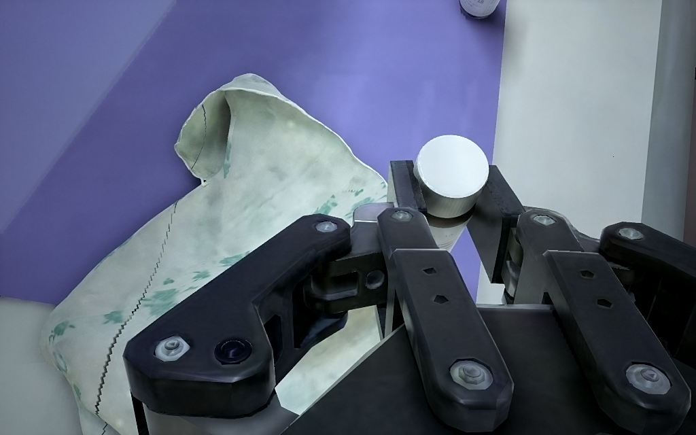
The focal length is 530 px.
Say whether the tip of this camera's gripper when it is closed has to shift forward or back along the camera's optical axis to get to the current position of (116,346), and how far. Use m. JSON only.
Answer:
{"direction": "forward", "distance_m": 0.058}

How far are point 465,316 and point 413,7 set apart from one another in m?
0.289

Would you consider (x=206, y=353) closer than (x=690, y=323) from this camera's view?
Yes

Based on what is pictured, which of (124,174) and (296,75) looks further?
(296,75)

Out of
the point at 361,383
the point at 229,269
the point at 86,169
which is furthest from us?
the point at 86,169

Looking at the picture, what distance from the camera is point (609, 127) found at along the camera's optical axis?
0.327 meters

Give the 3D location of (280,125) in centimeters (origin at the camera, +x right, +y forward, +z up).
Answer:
(-3.5, 27.5, 4.8)

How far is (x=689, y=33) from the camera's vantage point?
359 millimetres

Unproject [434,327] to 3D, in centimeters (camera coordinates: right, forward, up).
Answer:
(1.4, 8.4, -1.7)

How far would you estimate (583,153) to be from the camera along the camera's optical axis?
12.63 inches

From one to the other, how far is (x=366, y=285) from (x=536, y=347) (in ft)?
0.150

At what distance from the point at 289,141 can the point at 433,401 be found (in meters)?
0.215

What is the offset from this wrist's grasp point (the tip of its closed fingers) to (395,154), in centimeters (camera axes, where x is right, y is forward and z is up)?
(-0.2, 13.5, 2.8)

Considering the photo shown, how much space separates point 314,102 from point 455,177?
0.178m

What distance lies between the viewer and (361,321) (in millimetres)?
265

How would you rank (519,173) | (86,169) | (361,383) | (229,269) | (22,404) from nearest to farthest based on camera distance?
1. (361,383)
2. (229,269)
3. (22,404)
4. (86,169)
5. (519,173)

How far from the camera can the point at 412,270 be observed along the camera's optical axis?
0.099 m

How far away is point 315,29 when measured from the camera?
324 mm

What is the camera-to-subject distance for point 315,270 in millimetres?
121

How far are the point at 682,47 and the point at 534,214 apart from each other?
306 mm

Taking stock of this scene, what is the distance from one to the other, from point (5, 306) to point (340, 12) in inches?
9.78

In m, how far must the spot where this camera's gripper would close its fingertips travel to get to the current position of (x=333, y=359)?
0.130

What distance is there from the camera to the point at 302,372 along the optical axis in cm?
26.3

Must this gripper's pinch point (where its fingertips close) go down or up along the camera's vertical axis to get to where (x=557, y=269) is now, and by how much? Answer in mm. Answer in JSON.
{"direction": "down", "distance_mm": 19}

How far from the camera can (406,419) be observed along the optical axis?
0.076 metres

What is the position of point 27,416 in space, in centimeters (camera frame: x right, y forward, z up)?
(-15.6, 25.8, -9.7)

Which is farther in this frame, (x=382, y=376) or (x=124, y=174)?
(x=124, y=174)
